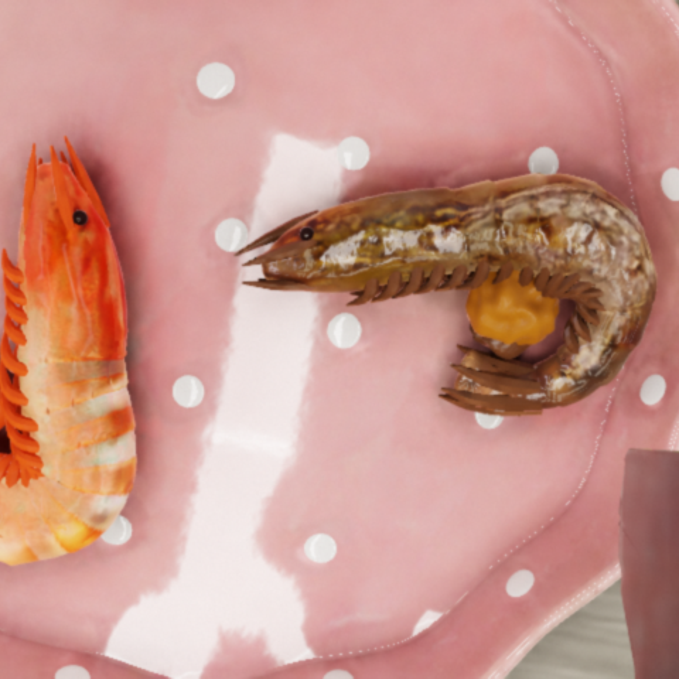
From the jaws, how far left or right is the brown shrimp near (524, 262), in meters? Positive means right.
+0.031
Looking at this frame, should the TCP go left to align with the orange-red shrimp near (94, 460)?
Yep.
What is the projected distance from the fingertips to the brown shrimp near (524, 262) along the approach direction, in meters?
0.109
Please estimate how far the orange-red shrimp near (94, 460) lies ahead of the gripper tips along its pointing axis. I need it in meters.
0.085
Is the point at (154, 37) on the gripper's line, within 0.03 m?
Nope.
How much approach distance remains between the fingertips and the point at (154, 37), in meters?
0.140
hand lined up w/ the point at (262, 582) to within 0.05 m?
Nope.
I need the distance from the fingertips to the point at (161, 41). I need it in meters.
0.147
